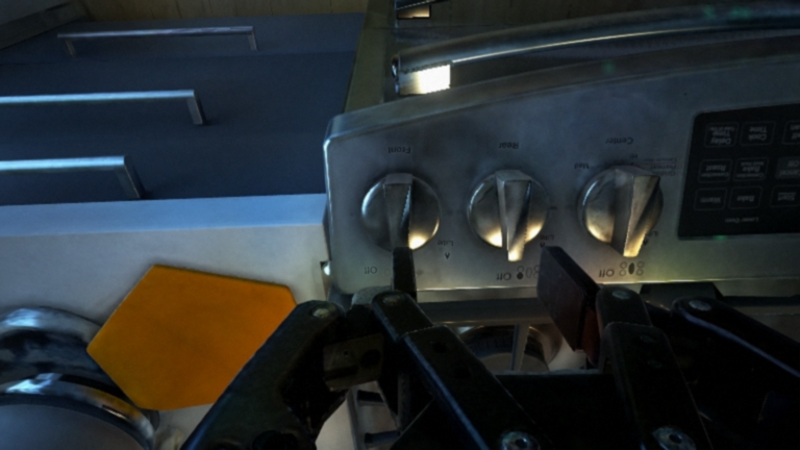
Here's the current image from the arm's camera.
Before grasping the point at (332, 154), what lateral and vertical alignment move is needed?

Needs 0.066 m to the left and 0.019 m up to point at the point at (332, 154).

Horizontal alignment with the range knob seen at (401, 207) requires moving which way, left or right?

Left!

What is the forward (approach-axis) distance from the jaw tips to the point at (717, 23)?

Something like 0.244 m.

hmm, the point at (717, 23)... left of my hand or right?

Going by the photo, right.

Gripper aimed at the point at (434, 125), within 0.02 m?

no

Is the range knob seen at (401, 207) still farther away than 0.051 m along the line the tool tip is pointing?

yes

